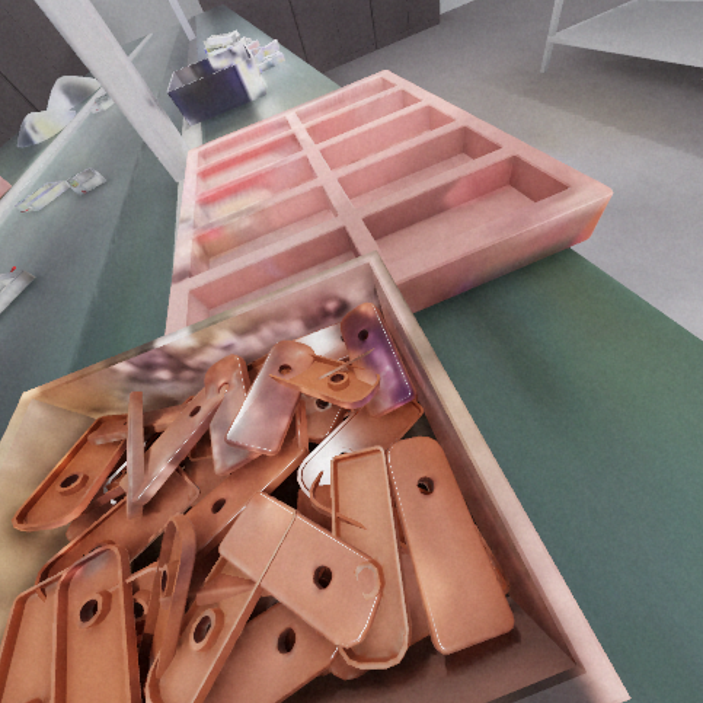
does the camera sit more than 31 centimetres from the dark box near (230, 85)

Yes

Tell me how far into the scene the surface at (24, 667) sits, measured from the camera. Don't use digits.

Eleven centimetres

Tell me: the surface at (223, 336) or the surface at (393, 274), which is nearer the camera?

The surface at (223, 336)

Of the two, the surface at (628, 491) and the surface at (619, 355), which one is farther back?

The surface at (619, 355)

Am I right that the surface at (350, 267) is closer to the camera than the surface at (400, 211), or not?

Yes

